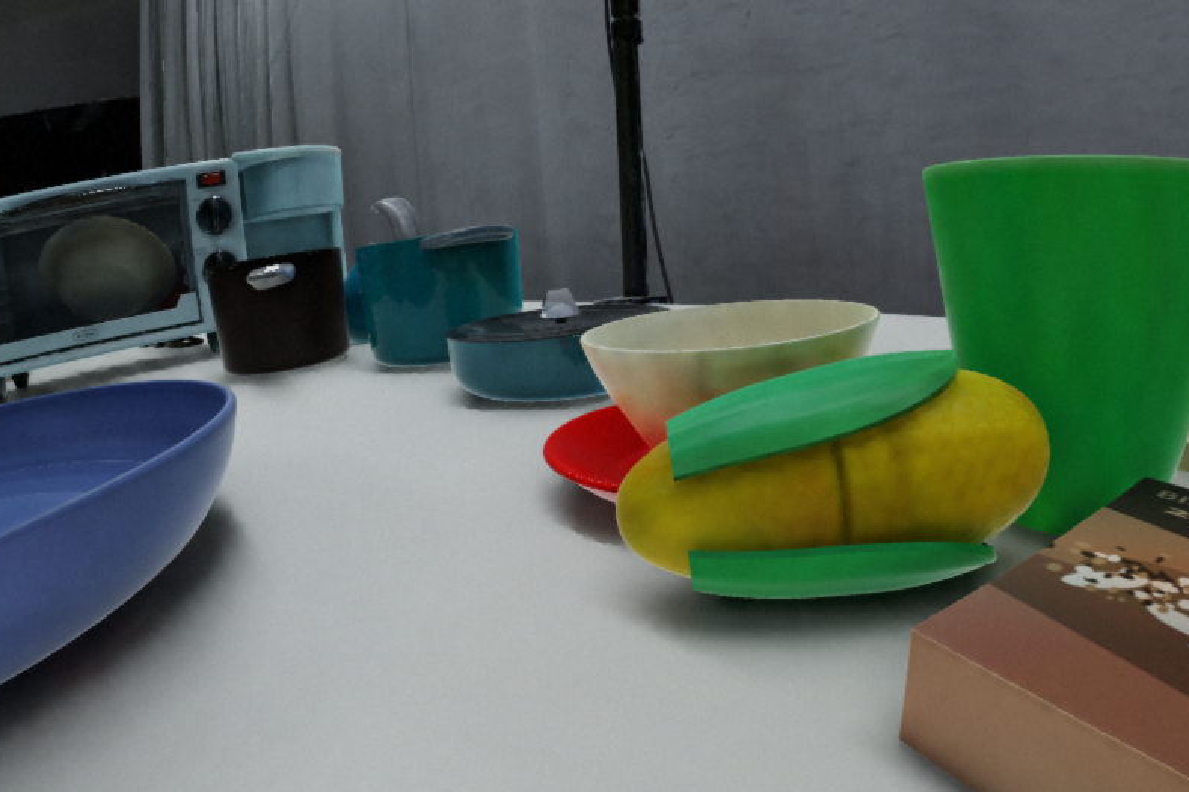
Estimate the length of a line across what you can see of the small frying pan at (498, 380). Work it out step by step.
True size ≈ 2.7 cm
Opposite edges: (526, 341), (528, 401)
Size in pixels = √((528 − 526)² + (401 − 341)²) = 60 px
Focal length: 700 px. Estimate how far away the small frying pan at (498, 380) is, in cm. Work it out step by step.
Depth = focal length × true size ÷ size in pixels = 700 × 2.7 ÷ 60 = 31.5 cm
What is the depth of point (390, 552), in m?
0.166
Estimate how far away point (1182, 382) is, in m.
0.107
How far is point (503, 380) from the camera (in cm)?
30.2
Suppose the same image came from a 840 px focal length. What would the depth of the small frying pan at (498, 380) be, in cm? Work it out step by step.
Depth = focal length × true size ÷ size in pixels = 840 × 2.7 ÷ 60 = 37.8 cm
